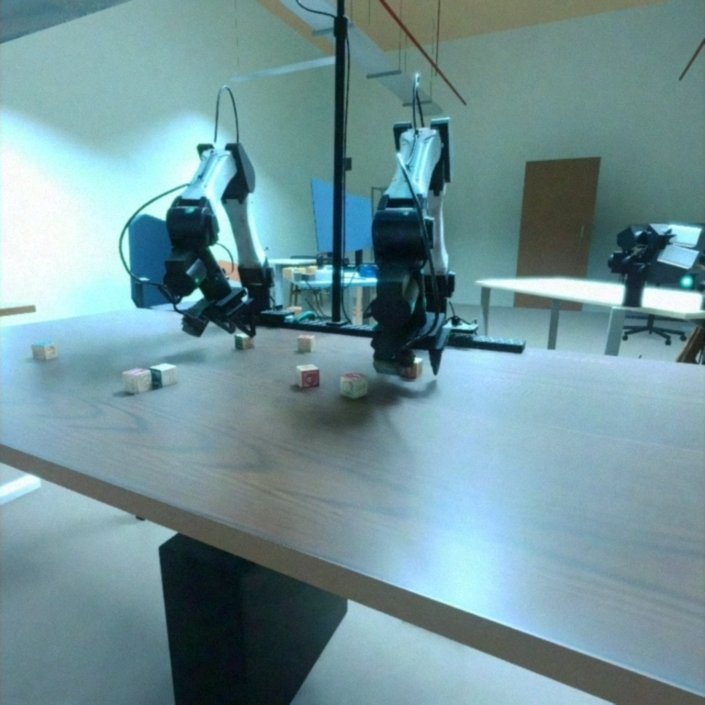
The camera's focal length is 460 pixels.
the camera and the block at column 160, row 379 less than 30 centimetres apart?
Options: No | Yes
No
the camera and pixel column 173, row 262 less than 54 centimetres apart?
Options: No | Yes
No
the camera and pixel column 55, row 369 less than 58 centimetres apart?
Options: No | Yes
No
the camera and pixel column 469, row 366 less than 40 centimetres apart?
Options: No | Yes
No
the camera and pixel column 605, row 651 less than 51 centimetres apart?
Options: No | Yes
Yes
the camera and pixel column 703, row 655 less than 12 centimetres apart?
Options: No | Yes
No
